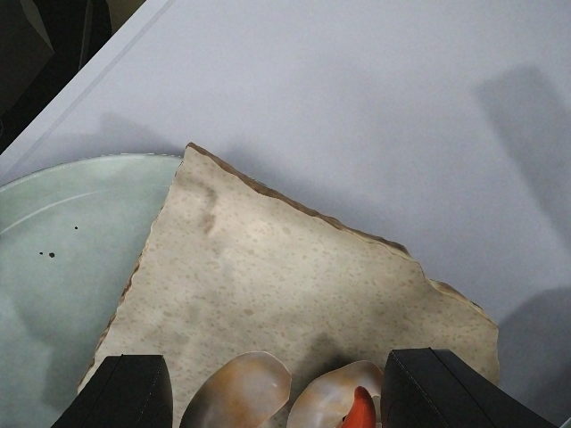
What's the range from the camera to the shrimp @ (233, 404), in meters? The camera is 0.117 m from the shrimp @ (233, 404).
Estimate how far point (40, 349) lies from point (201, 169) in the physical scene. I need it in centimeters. 9.3 cm or so.
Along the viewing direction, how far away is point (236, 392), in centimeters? Its depth is about 11.7 cm.
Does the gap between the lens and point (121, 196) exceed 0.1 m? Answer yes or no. yes
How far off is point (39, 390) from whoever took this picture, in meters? The depth is 0.192 m.
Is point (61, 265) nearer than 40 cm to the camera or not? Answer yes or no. yes
